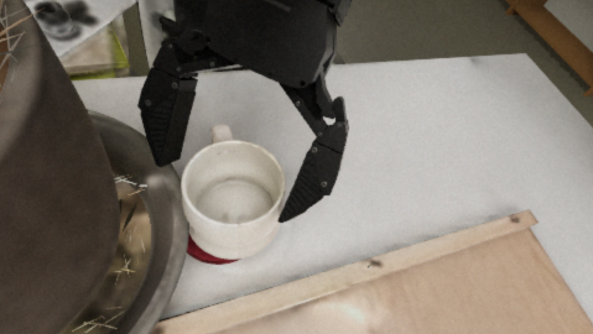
Q: Estimate the camera's range to the white cup at (237, 193). Tell me briefly.
A: Roughly 33.8 centimeters from the viewpoint.
Q: Of pixel (48, 321) and pixel (157, 111), which sits deeper in the scene? Tell me briefly.
A: It would be pixel (157, 111).
Q: Distance between the white cup at (237, 193) and pixel (157, 111) please
Tell me briefly.
A: It comes to 11.9 centimeters.
Q: Pixel (24, 88) nearer to the lens than pixel (346, 324)? (yes/no)
A: yes
Q: Find out if pixel (159, 99) is farther than 11 centimeters from the camera
(yes/no)
A: yes
Q: From this vantage point, how far off is pixel (113, 303)? Tell me briefly.
A: I'd estimate 27.1 centimeters.
Q: From the camera, how far is pixel (38, 121)? Tell me briefly.
A: Maybe 13.8 centimeters.
